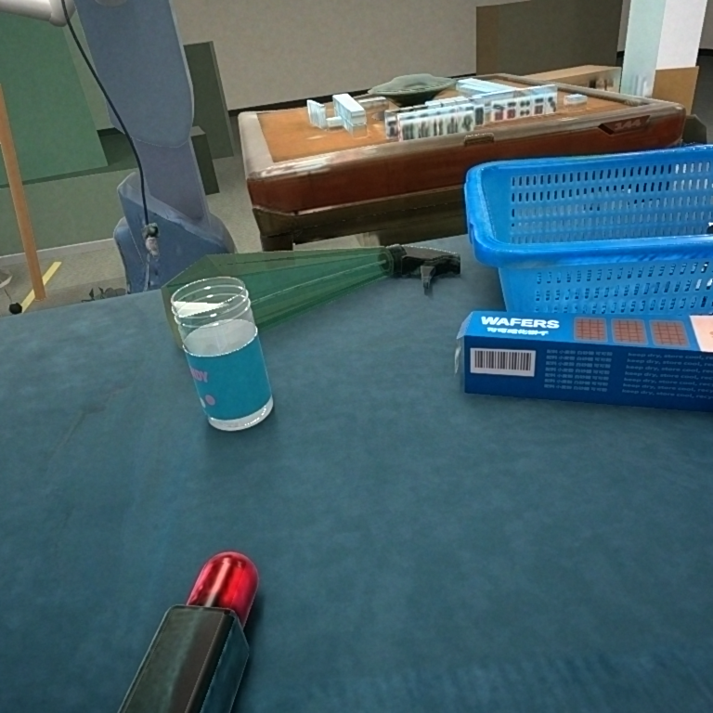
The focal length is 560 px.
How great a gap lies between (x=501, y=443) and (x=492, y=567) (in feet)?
0.34

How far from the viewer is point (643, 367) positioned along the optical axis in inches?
15.32

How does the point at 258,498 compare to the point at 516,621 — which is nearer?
the point at 516,621

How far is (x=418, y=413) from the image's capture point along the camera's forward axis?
429 mm

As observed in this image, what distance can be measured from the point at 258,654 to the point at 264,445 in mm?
162

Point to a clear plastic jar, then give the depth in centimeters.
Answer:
(216, 308), 38.1 centimeters

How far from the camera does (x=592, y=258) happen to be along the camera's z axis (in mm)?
409

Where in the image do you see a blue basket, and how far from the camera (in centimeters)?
(585, 268), 43.5 centimeters

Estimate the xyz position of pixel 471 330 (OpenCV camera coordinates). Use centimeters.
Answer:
(8.6, -2.0, 42.3)

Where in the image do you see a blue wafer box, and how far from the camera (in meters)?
(619, 360), 0.392 meters

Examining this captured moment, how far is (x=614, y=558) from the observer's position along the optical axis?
0.996ft

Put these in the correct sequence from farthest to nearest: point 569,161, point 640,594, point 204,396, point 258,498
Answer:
1. point 569,161
2. point 204,396
3. point 258,498
4. point 640,594

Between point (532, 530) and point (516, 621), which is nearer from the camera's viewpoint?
point (516, 621)

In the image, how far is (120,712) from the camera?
0.23 m

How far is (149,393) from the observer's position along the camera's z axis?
0.50 metres

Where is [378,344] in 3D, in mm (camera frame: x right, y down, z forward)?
(20, -11, 523)

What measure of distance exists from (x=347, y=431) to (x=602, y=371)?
0.618ft

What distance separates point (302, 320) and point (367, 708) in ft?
1.27

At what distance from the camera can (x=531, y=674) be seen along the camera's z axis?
0.844 ft

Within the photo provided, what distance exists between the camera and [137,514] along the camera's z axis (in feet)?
1.22
